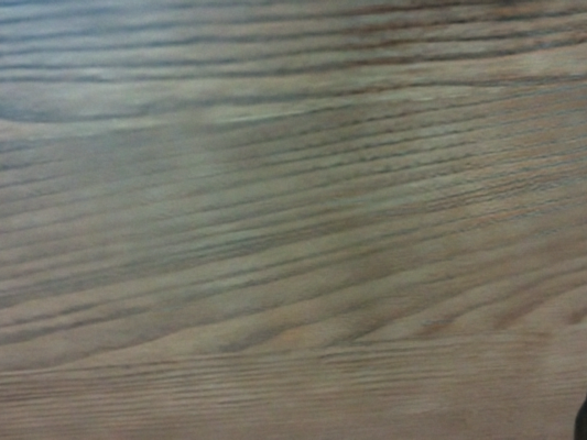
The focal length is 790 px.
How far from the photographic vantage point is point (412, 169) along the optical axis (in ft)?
0.879

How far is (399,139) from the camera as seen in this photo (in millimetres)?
259

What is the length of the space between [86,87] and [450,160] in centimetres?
12.1

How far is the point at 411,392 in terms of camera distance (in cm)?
35.3

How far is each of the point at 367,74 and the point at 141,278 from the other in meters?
0.122

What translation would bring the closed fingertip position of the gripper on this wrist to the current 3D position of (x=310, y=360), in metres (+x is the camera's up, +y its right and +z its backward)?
(-0.035, 0.013, -0.227)

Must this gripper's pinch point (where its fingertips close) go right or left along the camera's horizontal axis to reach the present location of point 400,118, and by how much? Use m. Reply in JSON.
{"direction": "right", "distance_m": 0.040}

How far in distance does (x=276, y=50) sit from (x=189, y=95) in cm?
3.2

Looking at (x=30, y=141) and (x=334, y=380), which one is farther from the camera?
(x=334, y=380)

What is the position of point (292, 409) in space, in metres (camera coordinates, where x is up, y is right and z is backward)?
(-0.087, 0.000, -0.362)

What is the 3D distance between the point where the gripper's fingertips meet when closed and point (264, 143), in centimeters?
15.8

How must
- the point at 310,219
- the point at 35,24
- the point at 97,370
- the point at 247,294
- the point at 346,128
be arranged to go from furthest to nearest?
the point at 97,370 > the point at 247,294 > the point at 310,219 > the point at 346,128 > the point at 35,24

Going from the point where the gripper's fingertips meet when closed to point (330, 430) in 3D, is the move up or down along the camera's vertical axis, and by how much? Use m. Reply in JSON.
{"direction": "down", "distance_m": 0.075}

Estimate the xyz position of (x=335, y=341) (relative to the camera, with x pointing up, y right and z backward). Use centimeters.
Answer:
(-5.1, 1.8, -32.9)

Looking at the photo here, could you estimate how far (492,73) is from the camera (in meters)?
0.242

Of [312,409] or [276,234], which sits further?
[312,409]

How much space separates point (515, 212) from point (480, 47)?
0.232 feet

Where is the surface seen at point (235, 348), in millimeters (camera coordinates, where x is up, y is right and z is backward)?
(-54, -25, -332)

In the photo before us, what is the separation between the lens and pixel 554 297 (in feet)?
1.022

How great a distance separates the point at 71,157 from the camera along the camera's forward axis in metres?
0.264

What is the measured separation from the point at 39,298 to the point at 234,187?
3.84 inches

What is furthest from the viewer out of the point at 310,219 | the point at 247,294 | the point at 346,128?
the point at 247,294

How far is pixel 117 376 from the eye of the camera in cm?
34.5

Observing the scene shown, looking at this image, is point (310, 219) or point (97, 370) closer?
point (310, 219)

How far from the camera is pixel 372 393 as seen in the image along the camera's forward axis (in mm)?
354

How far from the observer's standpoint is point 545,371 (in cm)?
34.4
